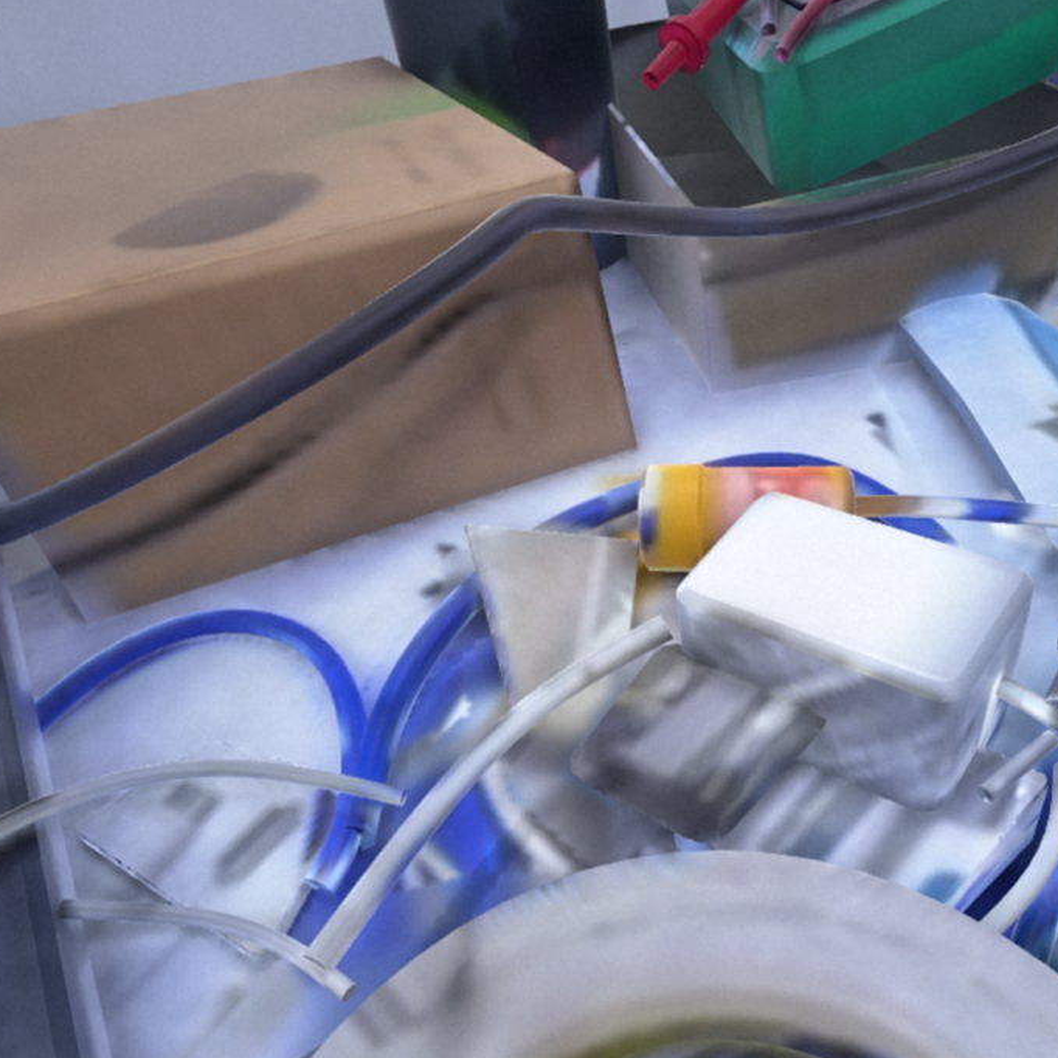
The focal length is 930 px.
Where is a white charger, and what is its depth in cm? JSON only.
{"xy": [843, 681], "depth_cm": 13.9}
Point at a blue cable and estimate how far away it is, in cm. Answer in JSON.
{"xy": [377, 757], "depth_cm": 17.6}
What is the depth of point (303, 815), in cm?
17.2
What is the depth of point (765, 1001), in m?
0.11
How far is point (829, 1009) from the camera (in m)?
0.11
